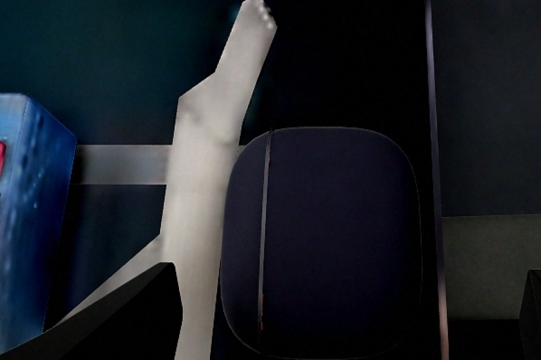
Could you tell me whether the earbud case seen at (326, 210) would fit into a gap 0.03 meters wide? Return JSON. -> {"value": false}
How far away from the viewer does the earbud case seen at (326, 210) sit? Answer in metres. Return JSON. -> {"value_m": 0.135}
